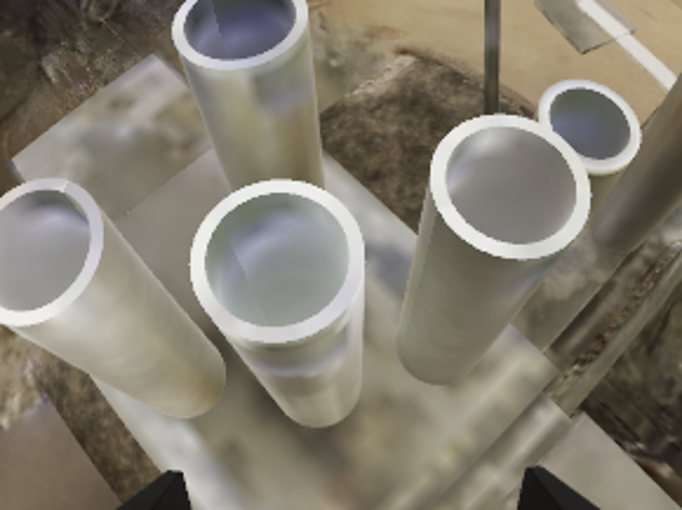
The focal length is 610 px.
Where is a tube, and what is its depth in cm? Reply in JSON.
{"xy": [295, 247], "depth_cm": 19.3}
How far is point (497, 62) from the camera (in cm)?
34.2
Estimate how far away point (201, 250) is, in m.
0.153
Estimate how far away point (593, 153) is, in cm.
26.5
